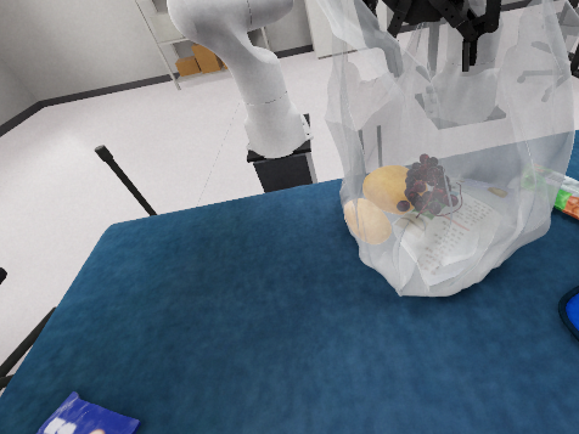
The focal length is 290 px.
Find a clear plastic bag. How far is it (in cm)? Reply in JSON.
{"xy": [498, 172], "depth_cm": 30.7}
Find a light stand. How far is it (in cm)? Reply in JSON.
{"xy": [127, 182], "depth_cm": 108.8}
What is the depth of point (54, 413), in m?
0.368
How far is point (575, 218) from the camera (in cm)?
47.1
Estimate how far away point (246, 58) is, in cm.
59.4
